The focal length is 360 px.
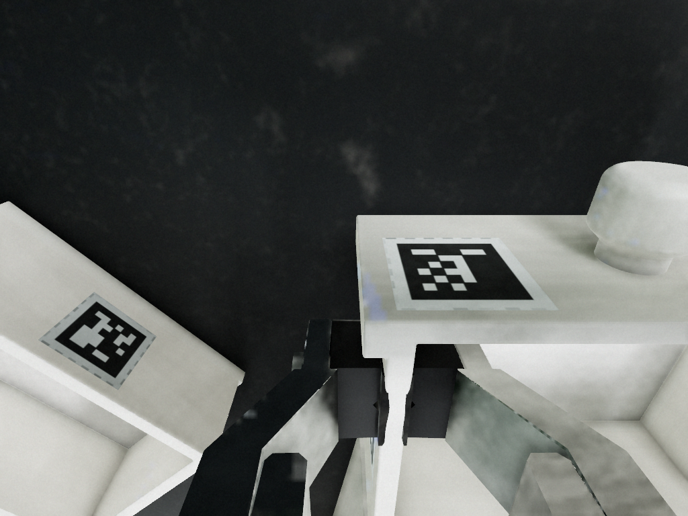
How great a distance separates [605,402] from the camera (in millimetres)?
123

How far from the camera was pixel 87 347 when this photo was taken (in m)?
0.112

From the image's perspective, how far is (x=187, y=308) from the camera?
0.145m

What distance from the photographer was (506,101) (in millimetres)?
112

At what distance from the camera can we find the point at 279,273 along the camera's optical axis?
0.138 meters

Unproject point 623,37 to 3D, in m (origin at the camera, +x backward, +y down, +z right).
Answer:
(-0.105, -0.064, 0.081)

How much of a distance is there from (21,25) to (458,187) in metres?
0.138

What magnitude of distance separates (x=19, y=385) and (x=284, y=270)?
129mm

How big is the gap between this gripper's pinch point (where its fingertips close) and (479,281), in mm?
28

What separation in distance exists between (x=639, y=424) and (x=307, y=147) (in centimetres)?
14.8

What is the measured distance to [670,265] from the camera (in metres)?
0.070

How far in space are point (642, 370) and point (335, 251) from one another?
107 mm

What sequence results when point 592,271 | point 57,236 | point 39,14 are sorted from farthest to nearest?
point 57,236 > point 39,14 > point 592,271

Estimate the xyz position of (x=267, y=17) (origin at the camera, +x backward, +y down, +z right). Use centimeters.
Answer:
(-10.2, -6.7, -2.1)

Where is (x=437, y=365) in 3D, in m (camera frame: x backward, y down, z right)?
(-0.064, 0.019, 0.016)

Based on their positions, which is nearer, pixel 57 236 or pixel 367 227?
pixel 367 227

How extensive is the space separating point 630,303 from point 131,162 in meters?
0.136

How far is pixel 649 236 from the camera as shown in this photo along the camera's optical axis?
2.41 inches

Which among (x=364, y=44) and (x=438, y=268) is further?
(x=364, y=44)

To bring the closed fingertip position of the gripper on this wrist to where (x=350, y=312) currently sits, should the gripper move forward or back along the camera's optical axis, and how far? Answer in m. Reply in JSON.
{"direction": "forward", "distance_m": 0.063}

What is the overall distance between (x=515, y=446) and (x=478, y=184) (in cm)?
8.9

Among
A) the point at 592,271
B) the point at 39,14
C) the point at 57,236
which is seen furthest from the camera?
the point at 57,236

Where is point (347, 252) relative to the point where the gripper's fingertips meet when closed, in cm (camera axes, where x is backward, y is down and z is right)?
(-5.1, -2.1, -0.8)

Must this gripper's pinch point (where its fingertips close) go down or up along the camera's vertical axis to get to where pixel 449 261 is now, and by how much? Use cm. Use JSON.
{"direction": "up", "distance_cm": 1.9}

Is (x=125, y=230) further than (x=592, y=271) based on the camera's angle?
Yes

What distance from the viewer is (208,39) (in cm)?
10.4

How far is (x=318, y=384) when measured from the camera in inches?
2.33
